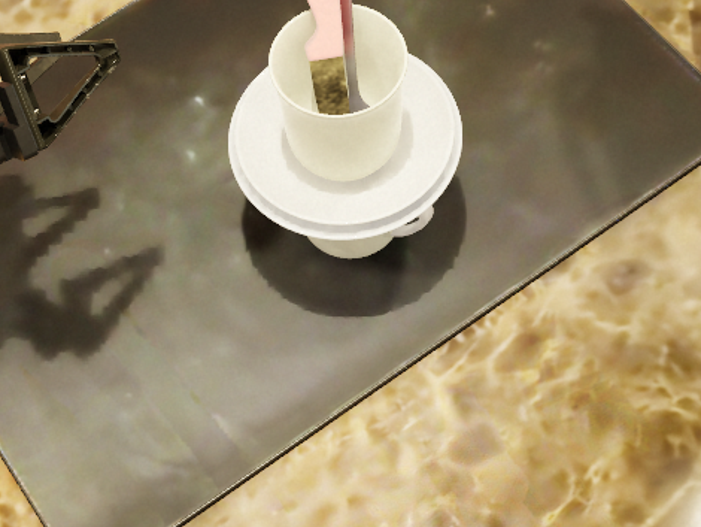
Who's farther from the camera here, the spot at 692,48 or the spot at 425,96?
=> The spot at 692,48
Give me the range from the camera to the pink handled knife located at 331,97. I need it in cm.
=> 97.2 centimetres
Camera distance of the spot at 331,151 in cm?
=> 95.5 centimetres
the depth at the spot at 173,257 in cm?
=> 111.0 centimetres
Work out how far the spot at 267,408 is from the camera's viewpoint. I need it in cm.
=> 105.3 centimetres
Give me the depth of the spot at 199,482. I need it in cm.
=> 102.9 centimetres
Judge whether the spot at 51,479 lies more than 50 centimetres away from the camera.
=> Yes
